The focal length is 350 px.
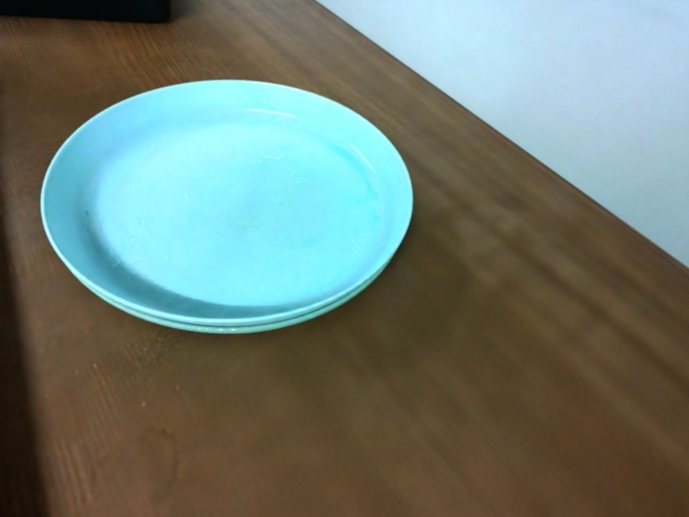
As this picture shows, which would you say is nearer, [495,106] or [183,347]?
[183,347]

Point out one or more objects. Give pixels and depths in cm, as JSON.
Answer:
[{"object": "plate", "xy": [186, 158], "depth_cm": 21.6}]

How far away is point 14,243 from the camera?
0.175m

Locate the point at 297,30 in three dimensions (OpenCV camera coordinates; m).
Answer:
(-0.050, -0.240, 0.372)

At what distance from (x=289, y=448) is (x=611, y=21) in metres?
0.312

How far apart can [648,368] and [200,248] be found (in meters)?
0.248

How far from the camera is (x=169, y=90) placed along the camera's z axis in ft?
0.738

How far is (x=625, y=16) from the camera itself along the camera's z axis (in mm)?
222

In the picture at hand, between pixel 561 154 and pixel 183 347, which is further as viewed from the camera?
pixel 561 154

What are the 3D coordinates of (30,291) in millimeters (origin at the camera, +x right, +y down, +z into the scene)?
(-144, 15, 163)

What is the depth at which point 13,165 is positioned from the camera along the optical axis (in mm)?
204

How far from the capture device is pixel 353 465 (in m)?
0.143

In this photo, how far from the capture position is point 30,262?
0.171 metres

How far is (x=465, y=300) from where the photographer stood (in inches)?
7.90

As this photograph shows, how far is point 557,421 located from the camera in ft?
0.549

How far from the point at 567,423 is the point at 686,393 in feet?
0.259

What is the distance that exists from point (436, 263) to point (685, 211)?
0.589 ft

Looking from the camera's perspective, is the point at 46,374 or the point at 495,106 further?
the point at 495,106
